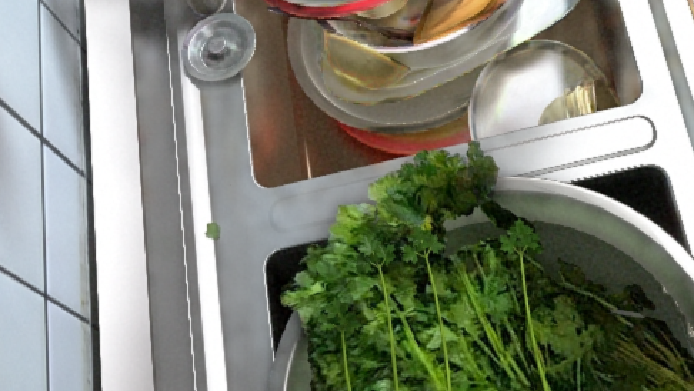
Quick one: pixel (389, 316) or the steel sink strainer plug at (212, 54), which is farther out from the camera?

steel sink strainer plug at (212, 54)

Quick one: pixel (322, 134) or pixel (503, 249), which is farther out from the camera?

pixel (322, 134)

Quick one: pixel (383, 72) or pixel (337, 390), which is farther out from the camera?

pixel (383, 72)

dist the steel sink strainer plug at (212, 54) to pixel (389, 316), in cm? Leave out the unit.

39.3

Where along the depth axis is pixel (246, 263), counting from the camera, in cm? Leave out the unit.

111.6

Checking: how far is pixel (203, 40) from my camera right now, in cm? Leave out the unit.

123.3

